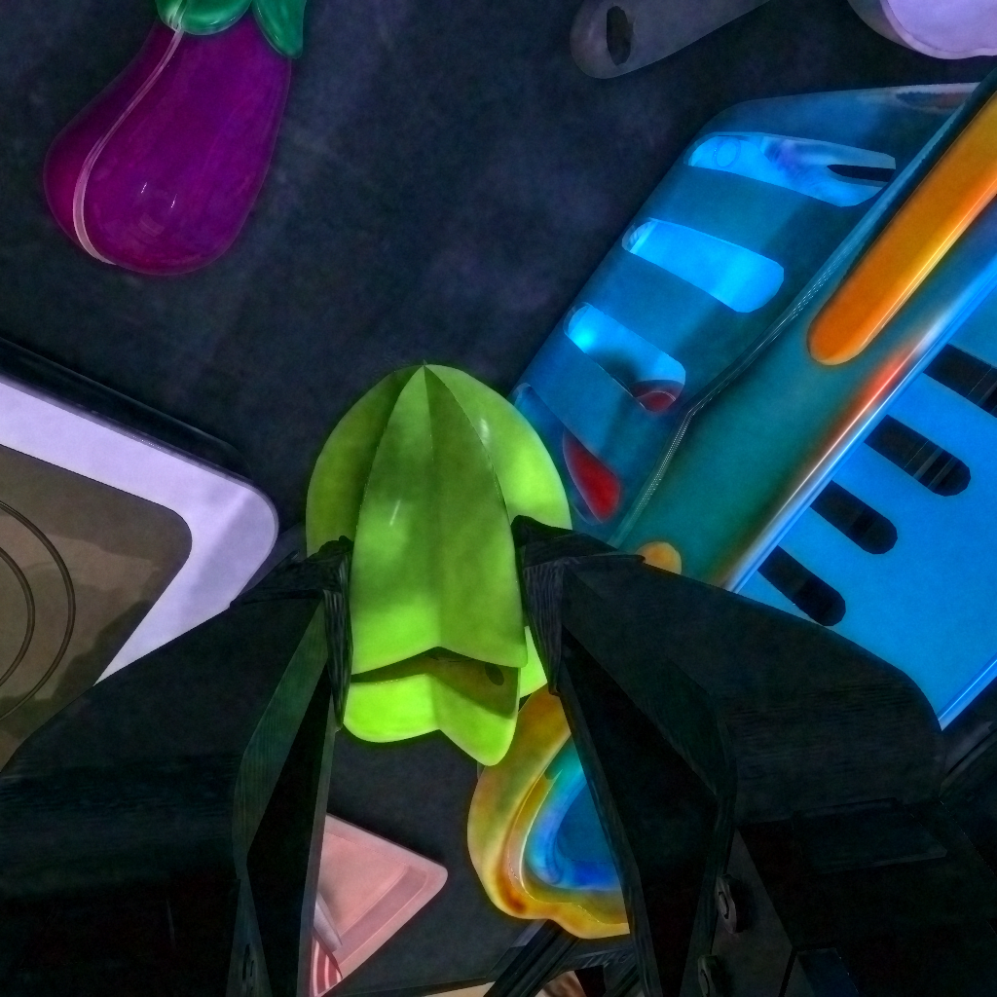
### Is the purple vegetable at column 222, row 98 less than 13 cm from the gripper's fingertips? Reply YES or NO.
YES.

